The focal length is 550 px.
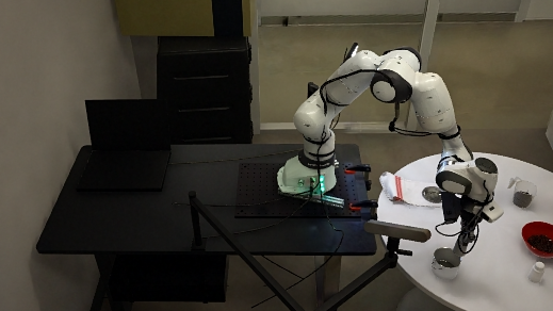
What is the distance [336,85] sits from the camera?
5.769 feet

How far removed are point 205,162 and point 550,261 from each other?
1353mm

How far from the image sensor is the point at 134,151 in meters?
2.315

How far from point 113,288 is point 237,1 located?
1.591 meters

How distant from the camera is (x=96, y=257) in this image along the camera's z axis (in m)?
2.326

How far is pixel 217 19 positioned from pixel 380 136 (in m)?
1.493

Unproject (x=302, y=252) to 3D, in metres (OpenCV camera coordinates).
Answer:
(0.087, 0.334, 1.910)

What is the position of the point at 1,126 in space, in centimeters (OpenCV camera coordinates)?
(-89.6, -9.5, 176.0)

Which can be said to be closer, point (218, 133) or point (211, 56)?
point (211, 56)

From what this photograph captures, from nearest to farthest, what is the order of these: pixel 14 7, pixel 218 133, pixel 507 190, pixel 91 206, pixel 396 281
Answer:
1. pixel 14 7
2. pixel 91 206
3. pixel 507 190
4. pixel 396 281
5. pixel 218 133

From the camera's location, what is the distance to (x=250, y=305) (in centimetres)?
277.7

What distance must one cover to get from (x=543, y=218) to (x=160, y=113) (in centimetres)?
158.5

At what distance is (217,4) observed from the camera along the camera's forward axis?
2.921 metres

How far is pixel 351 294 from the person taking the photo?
1461 millimetres

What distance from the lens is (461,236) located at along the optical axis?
1.947m

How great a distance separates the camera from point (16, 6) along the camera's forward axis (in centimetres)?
186.3

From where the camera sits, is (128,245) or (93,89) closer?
(128,245)

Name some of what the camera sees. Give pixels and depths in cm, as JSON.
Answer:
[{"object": "silver pot", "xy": [448, 268], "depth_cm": 195.1}, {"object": "white towel", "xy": [410, 193], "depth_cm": 232.6}, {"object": "measuring cup", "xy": [522, 198], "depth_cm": 223.3}, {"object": "red bowl", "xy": [543, 229], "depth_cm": 213.5}, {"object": "laptop", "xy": [134, 126], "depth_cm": 227.7}]
